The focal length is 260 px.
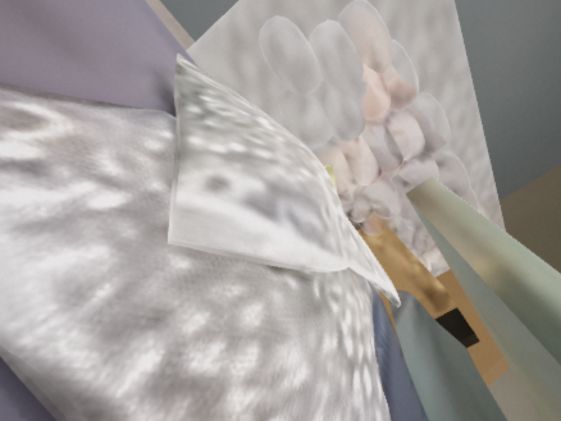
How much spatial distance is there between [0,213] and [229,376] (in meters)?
0.078

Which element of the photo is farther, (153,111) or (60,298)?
(153,111)

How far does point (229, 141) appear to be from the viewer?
0.461ft

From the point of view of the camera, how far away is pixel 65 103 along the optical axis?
12.7cm

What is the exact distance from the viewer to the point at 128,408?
0.072m

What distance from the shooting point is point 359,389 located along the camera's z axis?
139 mm

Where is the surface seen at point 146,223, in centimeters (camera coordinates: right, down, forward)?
(-4.8, 0.5, 11.0)

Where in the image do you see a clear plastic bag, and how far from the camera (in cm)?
[237, 188], 10.7 cm

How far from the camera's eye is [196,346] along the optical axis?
0.088 m

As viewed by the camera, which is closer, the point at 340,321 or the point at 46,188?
the point at 46,188

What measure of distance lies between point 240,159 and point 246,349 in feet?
0.265

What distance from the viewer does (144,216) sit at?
0.367 ft

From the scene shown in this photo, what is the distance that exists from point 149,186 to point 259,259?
0.224ft

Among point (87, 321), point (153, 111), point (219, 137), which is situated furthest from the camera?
point (153, 111)

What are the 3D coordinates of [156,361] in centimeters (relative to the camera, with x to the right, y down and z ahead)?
(-3.3, 4.3, 8.1)

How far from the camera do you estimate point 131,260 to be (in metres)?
0.097

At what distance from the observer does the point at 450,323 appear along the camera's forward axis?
1.330ft

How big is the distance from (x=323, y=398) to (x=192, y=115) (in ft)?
0.502
